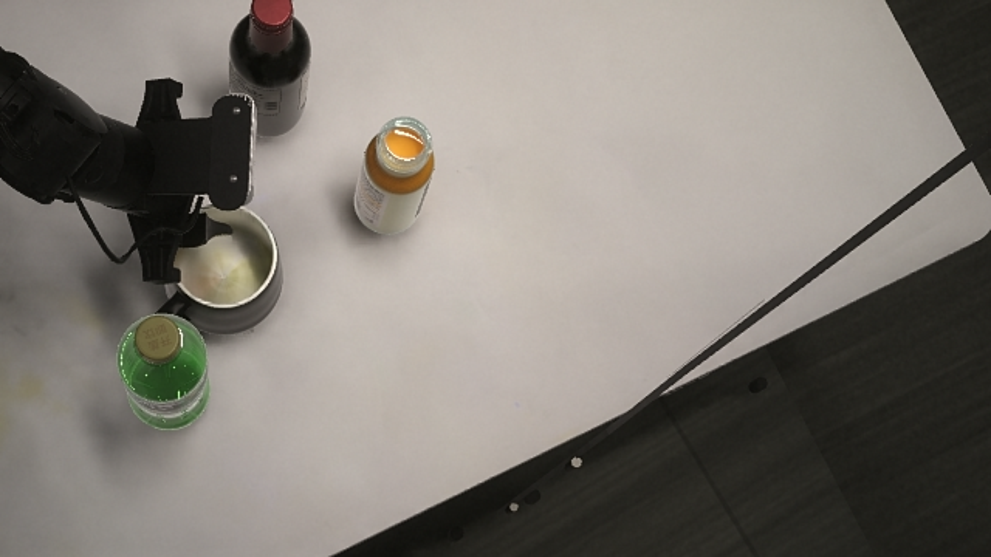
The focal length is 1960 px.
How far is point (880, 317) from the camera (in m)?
2.41
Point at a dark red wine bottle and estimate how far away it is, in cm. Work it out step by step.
Location: (279, 54)
Endpoints: (229, 75), (309, 75)
Size in pixels = 309 − 229 = 80 px
Physical size ≈ 6.0 cm
Depth = focal length × physical size / size in pixels = 1960 × 6.0 / 80 = 147.0 cm
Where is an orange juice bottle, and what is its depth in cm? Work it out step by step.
Location: (397, 157)
Endpoints: (362, 164), (428, 186)
Size in pixels = √((428 − 362)² + (186 − 164)²) = 70 px
Physical size ≈ 5.3 cm
Depth = focal length × physical size / size in pixels = 1960 × 5.3 / 70 = 148.4 cm
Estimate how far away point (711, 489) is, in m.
2.34
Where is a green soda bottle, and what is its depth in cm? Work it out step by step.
Location: (180, 384)
Endpoints: (120, 376), (208, 367)
Size in pixels = √((208 − 120)² + (376 − 367)²) = 88 px
Physical size ≈ 6.1 cm
Depth = focal length × physical size / size in pixels = 1960 × 6.1 / 88 = 135.9 cm
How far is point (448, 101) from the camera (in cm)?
161.7
